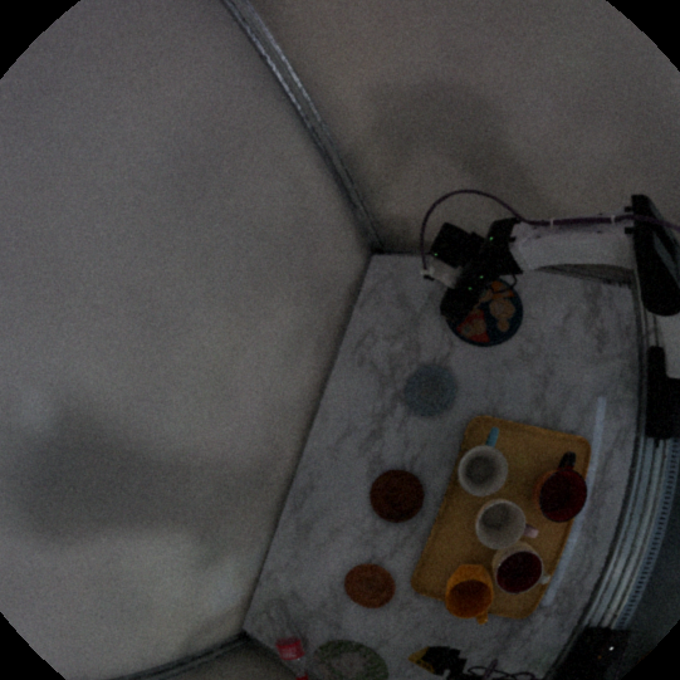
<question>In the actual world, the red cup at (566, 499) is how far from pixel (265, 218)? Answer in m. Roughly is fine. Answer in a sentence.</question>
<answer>The distance from the red cup at (566, 499) to pixel (265, 218) is 0.74 m.</answer>
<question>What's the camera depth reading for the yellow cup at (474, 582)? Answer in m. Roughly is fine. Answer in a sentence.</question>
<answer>Relative to the camera, the yellow cup at (474, 582) sits at a depth of 0.39 m.</answer>
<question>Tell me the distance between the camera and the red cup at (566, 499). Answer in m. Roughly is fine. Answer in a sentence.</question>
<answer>Looking through the camera, the red cup at (566, 499) is about 0.38 m away.</answer>
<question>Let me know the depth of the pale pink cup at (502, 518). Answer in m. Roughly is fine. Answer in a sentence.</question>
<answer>Seen from the camera, the pale pink cup at (502, 518) lies at a depth of 0.43 m.</answer>
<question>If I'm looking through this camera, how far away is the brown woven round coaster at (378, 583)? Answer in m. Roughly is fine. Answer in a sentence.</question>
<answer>Measured from the camera, the brown woven round coaster at (378, 583) is 0.46 m away.</answer>
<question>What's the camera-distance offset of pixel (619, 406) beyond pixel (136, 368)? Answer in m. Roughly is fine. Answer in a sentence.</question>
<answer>From the viewpoint, pixel (619, 406) is farther than pixel (136, 368) by approximately 0.10 m.</answer>
